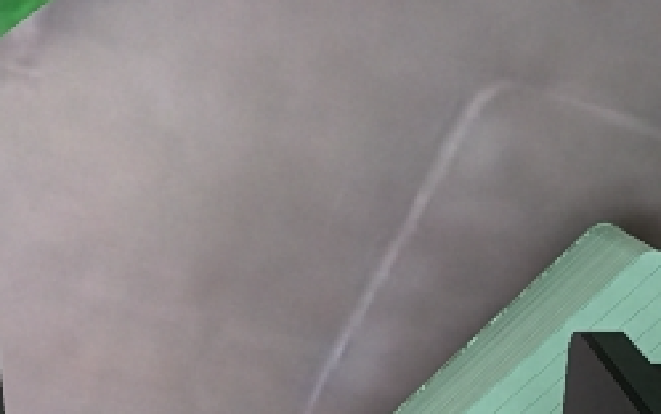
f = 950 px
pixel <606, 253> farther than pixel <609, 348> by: 17 centimeters
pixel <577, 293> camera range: 30 centimeters
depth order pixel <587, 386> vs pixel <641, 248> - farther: Pixel <641, 248>
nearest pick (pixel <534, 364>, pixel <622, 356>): Pixel <622, 356>
